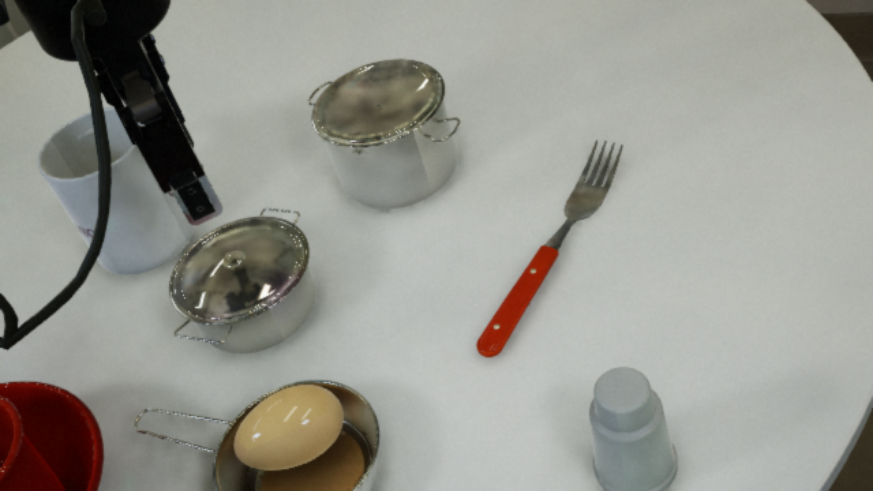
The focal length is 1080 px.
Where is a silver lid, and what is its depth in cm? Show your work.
Location: (239, 258)
Edge pixels: (176, 301), (300, 238)
Apparent size = √((300 − 176)² + (301 − 238)²) = 139 px
Physical size ≈ 9.1 cm
Distance = focal length × physical size ÷ apparent size = 1080 × 9.1 ÷ 139 = 70.7 cm
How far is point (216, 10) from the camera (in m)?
1.057
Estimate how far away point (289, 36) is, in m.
0.992
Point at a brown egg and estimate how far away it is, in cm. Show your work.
Location: (281, 418)
Edge pixels: (236, 455), (339, 403)
Apparent size = √((339 − 236)² + (455 − 403)²) = 115 px
Physical size ≈ 6.6 cm
Distance = focal length × physical size ÷ apparent size = 1080 × 6.6 ÷ 115 = 62.0 cm
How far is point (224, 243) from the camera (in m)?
0.734
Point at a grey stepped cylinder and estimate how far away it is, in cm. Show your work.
Location: (622, 460)
Edge pixels: (590, 432), (668, 427)
Apparent size = √((668 − 590)² + (432 − 427)²) = 78 px
Physical size ≈ 4.0 cm
Distance = focal length × physical size ÷ apparent size = 1080 × 4.0 ÷ 78 = 55.4 cm
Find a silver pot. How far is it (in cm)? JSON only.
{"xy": [257, 337], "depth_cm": 70.8}
